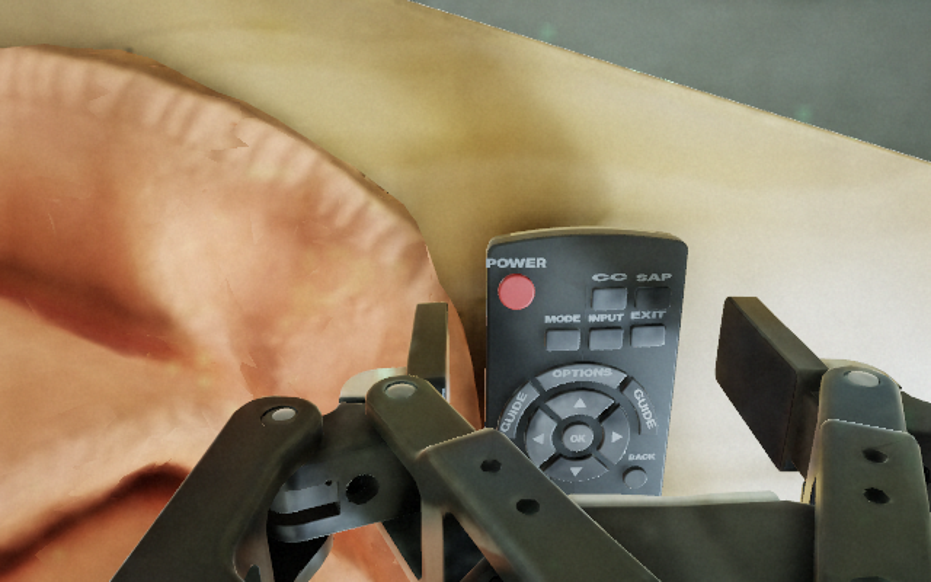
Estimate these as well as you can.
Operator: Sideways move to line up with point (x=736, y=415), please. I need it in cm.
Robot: right 5
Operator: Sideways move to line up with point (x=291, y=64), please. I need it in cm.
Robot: left 7
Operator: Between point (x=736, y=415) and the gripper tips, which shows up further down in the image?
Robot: point (x=736, y=415)
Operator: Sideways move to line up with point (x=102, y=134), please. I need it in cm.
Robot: left 11
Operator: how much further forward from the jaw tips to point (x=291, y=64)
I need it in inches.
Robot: 1
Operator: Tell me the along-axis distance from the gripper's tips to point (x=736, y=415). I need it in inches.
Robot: 1
